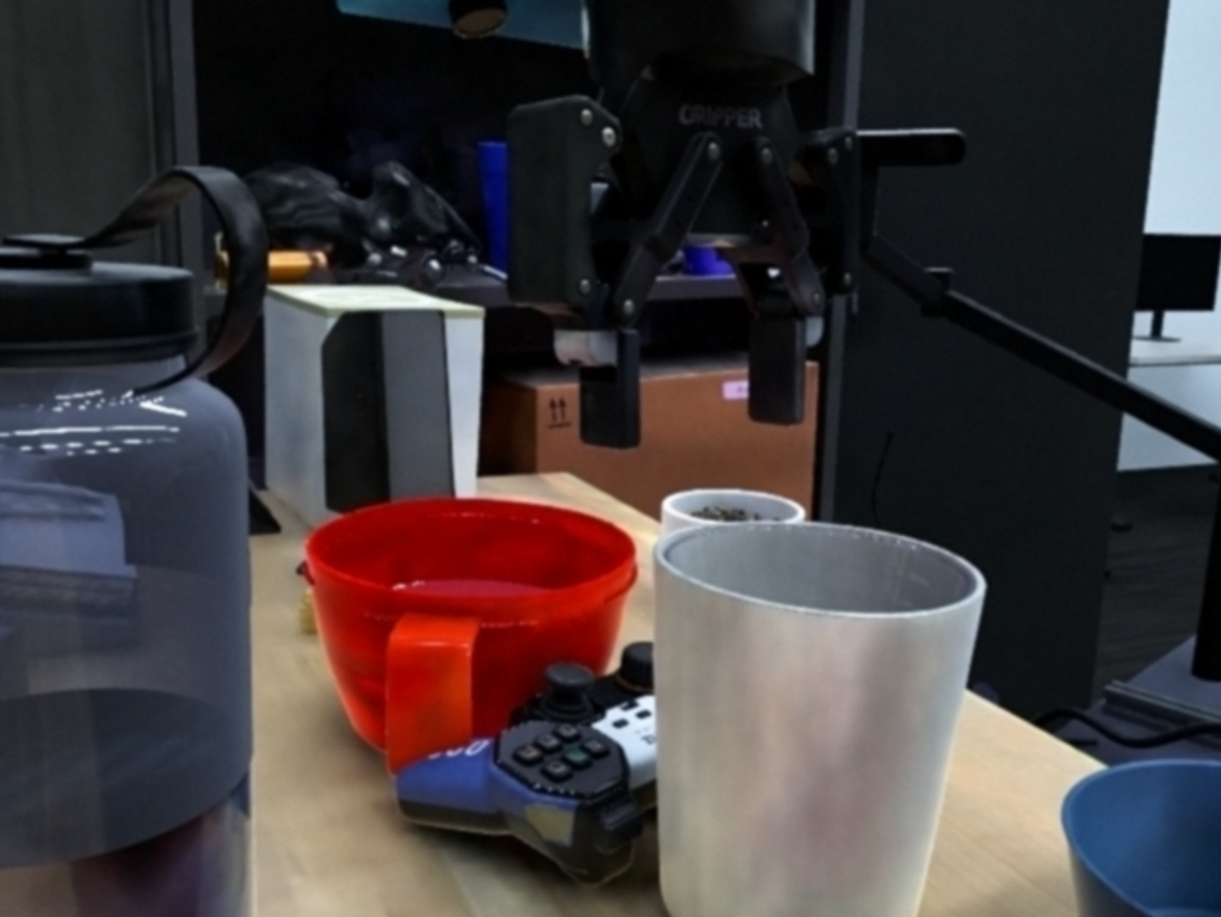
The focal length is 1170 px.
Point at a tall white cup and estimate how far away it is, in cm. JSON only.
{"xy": [774, 819], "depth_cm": 32.9}
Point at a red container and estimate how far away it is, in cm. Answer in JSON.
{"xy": [485, 574], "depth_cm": 56.7}
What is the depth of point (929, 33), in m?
1.56
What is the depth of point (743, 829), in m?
0.33
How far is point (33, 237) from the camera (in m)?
0.25
